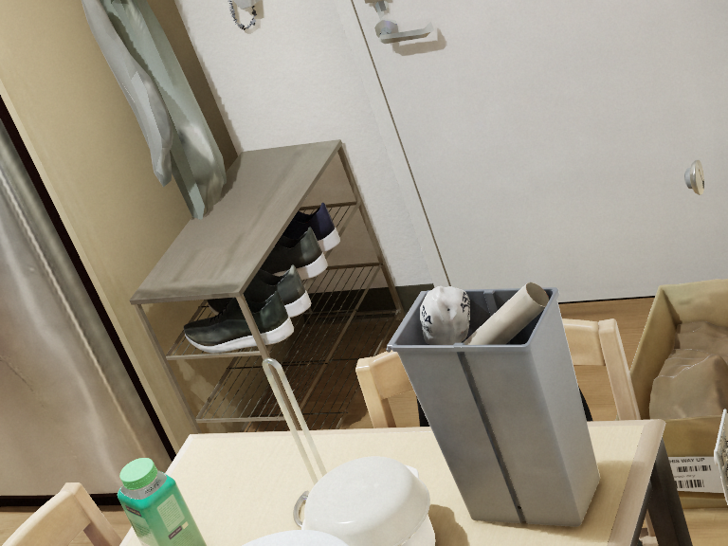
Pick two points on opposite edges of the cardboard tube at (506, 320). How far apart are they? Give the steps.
Physical size ≈ 4.4 cm
Endpoints: (497, 310), (518, 332)
Apparent size = √((518 − 497)² + (332 − 310)²) = 30 px
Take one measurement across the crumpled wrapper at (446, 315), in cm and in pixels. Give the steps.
Physical size ≈ 7.4 cm
Endpoints: (420, 315), (469, 315)
Apparent size = 469 − 420 = 49 px
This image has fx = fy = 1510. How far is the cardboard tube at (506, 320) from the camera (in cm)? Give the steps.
Depth = focal length × physical size / apparent size = 1510 × 4.4 / 30 = 221.5 cm
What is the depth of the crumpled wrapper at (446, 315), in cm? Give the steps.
Depth = focal length × physical size / apparent size = 1510 × 7.4 / 49 = 228.0 cm
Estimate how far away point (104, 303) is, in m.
3.697
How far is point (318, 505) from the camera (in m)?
2.293
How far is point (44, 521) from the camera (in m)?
2.576
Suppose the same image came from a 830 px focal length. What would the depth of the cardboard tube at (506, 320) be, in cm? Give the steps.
Depth = focal length × physical size / apparent size = 830 × 4.4 / 30 = 121.7 cm
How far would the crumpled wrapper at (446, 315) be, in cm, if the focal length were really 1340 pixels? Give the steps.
Depth = focal length × physical size / apparent size = 1340 × 7.4 / 49 = 202.4 cm
